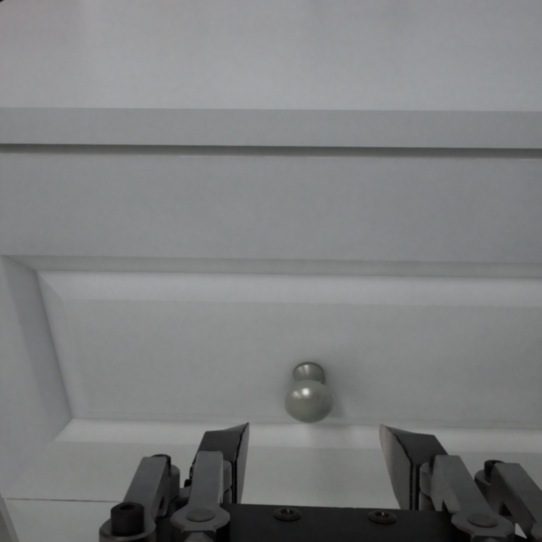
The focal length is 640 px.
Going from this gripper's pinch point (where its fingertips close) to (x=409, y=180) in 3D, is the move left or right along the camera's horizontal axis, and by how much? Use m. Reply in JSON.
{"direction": "right", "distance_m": 0.040}

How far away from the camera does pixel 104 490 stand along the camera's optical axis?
1.232 ft

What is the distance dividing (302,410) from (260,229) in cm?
8.7

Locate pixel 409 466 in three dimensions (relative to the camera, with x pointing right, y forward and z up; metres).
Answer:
(0.037, 0.173, -0.053)

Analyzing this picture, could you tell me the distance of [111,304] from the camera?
29.9cm

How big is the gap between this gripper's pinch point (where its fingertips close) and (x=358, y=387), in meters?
0.097

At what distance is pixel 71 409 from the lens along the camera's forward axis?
0.346 m

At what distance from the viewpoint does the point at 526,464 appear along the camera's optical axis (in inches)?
13.79

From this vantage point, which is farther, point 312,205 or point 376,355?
point 376,355

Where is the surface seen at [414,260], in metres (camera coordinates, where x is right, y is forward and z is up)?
(0.063, 0.280, 0.005)

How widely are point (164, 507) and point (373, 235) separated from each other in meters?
0.160

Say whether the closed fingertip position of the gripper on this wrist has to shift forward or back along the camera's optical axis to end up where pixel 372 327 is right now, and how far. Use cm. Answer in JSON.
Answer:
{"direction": "forward", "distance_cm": 7.1}

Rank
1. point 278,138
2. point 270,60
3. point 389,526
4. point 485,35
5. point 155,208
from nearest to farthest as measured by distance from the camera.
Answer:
point 389,526 < point 278,138 < point 155,208 < point 270,60 < point 485,35

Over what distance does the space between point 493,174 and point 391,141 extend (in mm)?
45

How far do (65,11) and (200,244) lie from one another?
198mm

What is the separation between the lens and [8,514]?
409 millimetres

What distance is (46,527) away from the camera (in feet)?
1.311

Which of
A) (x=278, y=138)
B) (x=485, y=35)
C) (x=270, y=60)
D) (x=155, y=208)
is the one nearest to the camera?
(x=278, y=138)

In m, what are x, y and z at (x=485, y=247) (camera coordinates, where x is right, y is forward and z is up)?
(0.092, 0.275, 0.010)

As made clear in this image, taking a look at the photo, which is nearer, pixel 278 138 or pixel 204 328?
pixel 278 138

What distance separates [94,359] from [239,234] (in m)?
0.105

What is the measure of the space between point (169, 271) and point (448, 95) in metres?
0.142

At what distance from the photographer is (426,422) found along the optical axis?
1.109 feet

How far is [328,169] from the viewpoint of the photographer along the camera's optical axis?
257 millimetres

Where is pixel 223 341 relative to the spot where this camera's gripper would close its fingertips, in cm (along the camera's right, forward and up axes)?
(-3.8, 8.0, 2.3)

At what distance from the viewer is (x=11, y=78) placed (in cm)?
27.4

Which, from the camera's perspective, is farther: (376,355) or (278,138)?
(376,355)
